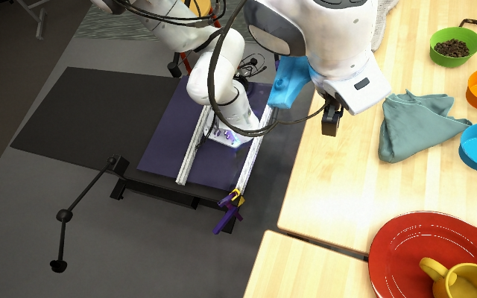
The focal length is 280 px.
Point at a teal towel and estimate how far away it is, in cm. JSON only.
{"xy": [403, 128], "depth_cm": 70.0}
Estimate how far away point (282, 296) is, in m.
0.633
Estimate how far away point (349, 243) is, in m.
0.653
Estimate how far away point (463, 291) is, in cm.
55.0
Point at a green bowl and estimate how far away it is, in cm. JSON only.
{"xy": [449, 32], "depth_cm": 81.8}
